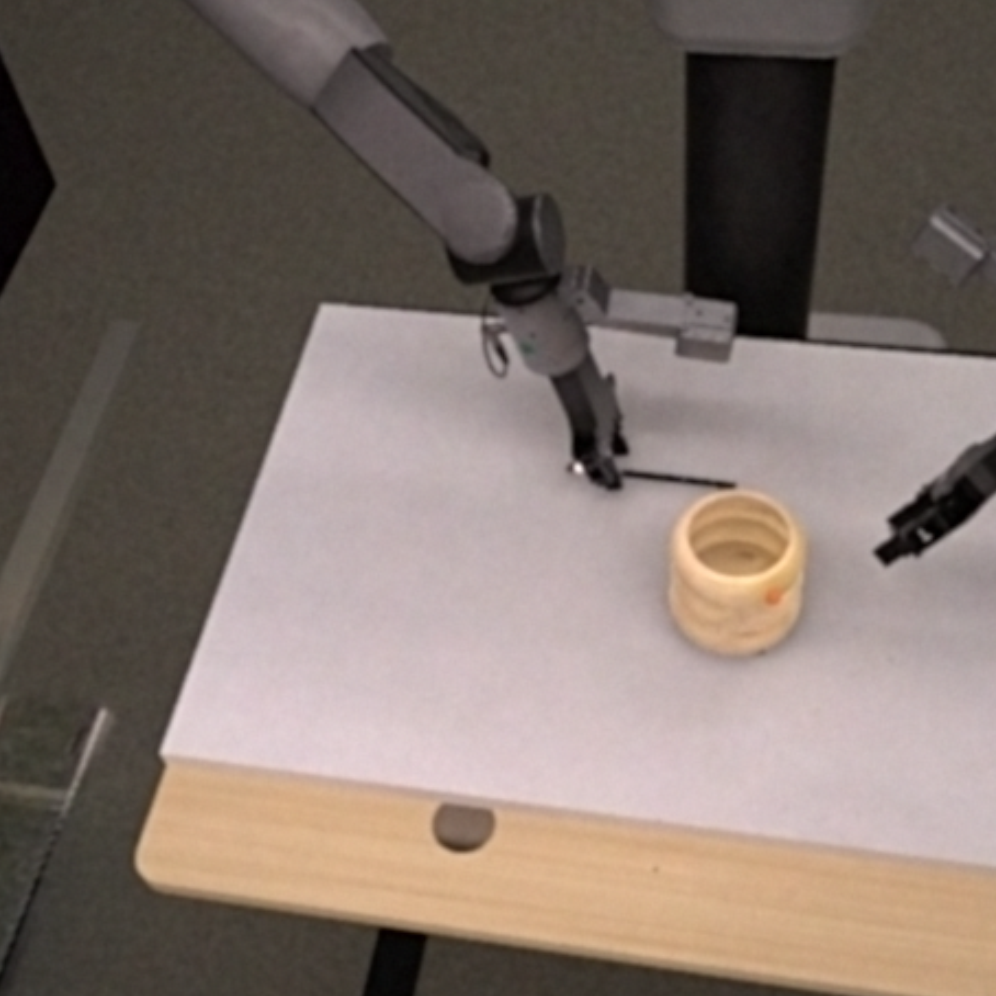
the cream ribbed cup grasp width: 0.1 metres
